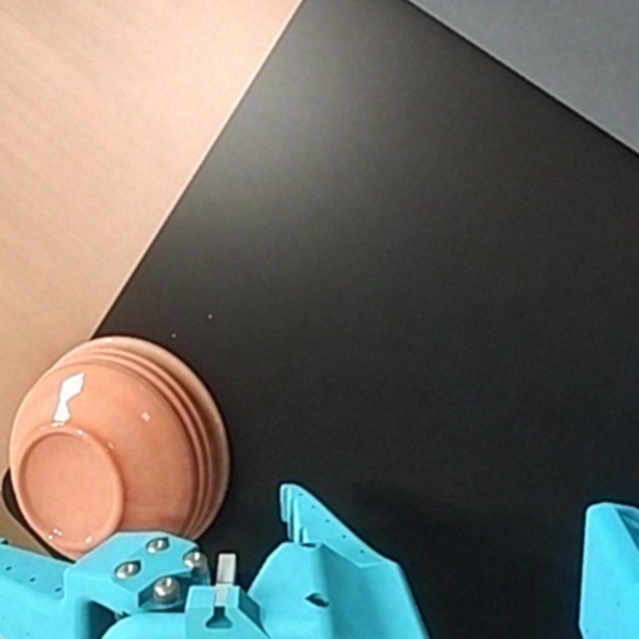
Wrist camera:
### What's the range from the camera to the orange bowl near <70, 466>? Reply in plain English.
The range from the camera to the orange bowl near <70, 466> is 22.5 centimeters.

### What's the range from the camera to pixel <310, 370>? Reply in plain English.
The range from the camera to pixel <310, 370> is 24.2 centimeters.

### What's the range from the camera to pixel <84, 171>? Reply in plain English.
The range from the camera to pixel <84, 171> is 25.1 centimeters.

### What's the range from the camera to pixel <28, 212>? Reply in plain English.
The range from the camera to pixel <28, 212> is 26.1 centimeters.

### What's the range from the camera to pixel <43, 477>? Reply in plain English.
The range from the camera to pixel <43, 477> is 22.9 centimeters.

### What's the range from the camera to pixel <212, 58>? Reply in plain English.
The range from the camera to pixel <212, 58> is 22.9 centimeters.

